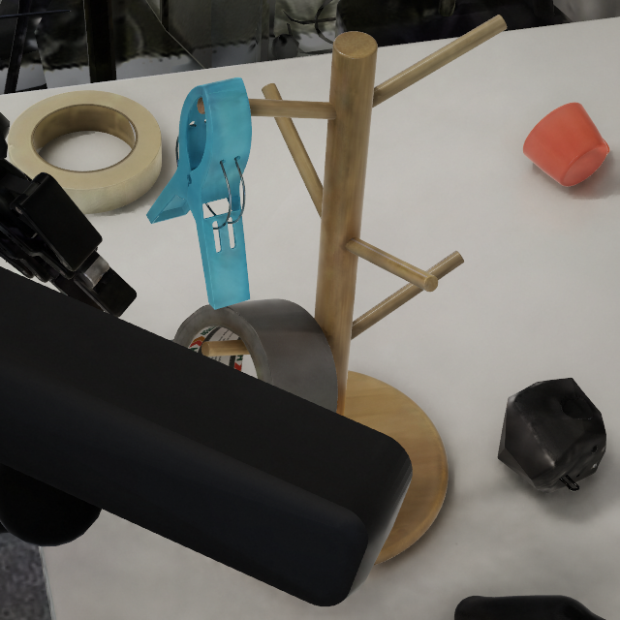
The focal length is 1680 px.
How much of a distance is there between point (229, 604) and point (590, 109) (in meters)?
0.561

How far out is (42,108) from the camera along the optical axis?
1.306 metres

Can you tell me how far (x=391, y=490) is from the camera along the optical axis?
14.15 inches

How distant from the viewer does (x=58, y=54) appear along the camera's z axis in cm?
198.7

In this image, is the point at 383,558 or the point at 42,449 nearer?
the point at 42,449

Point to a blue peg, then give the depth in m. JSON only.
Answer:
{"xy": [214, 140], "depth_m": 0.826}

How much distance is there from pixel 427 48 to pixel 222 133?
62.7 cm

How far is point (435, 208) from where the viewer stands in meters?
1.284

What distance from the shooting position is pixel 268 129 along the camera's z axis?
52.77 inches

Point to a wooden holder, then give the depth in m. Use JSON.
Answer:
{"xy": [335, 297], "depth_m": 0.968}

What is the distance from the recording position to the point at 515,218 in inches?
50.41

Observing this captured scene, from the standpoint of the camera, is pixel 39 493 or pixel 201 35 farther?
pixel 201 35

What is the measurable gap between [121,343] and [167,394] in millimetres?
19

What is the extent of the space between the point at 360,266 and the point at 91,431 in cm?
88.6

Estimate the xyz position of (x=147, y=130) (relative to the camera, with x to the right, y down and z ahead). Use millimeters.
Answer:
(-125, -138, 1294)

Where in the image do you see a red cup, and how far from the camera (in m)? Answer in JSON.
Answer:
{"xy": [574, 143], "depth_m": 1.274}

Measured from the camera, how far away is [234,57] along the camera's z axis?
2214mm

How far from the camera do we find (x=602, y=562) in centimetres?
106.2

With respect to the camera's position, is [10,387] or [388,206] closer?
[10,387]

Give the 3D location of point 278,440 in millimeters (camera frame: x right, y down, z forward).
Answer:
(-7, 28, 358)

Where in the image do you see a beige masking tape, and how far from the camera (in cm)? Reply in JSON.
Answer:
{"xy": [140, 135], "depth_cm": 129.0}
